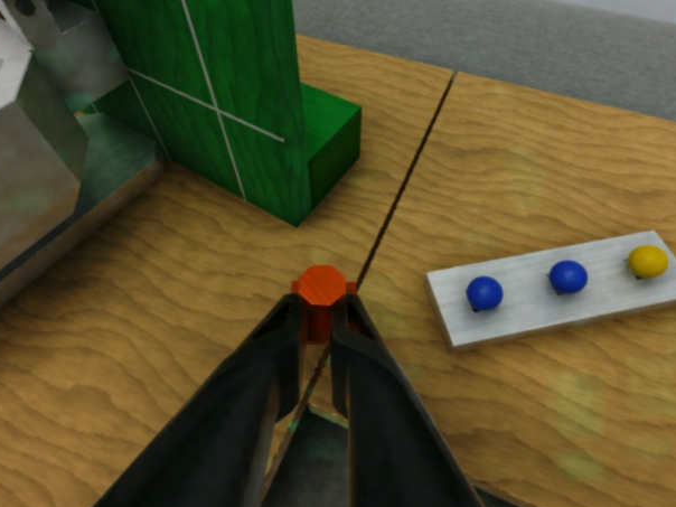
From this vantage point, how far off is the blue ball at pixel (480,291)? Answer: approx. 111 millimetres
Would the yellow ball at pixel (654,257) be more than 200 millimetres from the camera in this shot? Return a boolean. Answer: false
Is the spot at pixel (319,437) at less than 58 millimetres from the camera? Return a boolean. Answer: false
Work out how far the spot at pixel (37,255) is from the camera's viewpoint. Answer: approx. 129 millimetres
